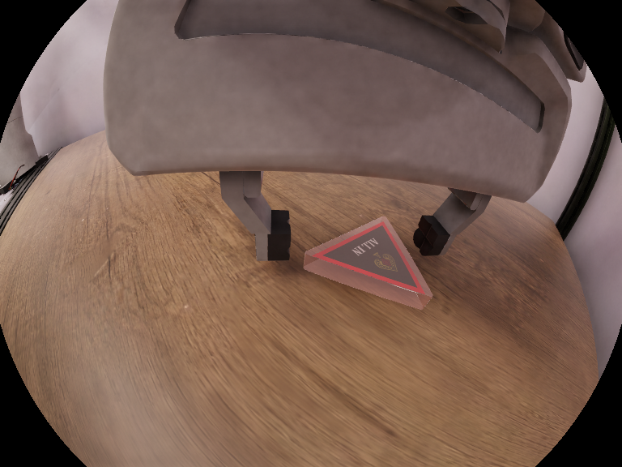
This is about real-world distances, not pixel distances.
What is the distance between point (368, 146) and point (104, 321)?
136 mm

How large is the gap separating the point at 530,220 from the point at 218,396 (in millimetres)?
402

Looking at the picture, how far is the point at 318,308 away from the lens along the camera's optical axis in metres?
0.10

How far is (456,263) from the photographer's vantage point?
0.13 meters

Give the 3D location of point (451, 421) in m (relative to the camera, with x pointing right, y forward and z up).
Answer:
(0.056, 0.054, -0.075)

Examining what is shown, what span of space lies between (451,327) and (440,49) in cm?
11.8

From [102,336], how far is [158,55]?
4.48 inches

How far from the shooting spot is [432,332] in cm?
8.9

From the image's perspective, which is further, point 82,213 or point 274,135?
point 82,213

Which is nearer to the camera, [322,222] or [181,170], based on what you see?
[181,170]

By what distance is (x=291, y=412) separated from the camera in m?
0.06

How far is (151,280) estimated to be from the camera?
9.5 centimetres

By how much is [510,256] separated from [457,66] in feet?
0.59

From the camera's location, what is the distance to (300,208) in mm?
160

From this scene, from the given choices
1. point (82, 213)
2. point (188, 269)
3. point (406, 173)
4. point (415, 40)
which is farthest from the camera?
point (82, 213)

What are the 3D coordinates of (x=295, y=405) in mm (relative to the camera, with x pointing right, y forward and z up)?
(-6, 62, -61)

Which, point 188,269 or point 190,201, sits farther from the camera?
point 190,201

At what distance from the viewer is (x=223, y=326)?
0.275 feet

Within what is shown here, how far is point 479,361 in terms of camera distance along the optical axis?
74mm

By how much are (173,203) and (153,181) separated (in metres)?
0.06

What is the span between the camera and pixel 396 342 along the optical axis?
8.5cm

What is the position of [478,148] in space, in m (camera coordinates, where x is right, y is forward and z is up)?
(0.061, 0.062, 0.031)

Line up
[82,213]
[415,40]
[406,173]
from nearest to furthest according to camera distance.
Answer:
[415,40]
[406,173]
[82,213]
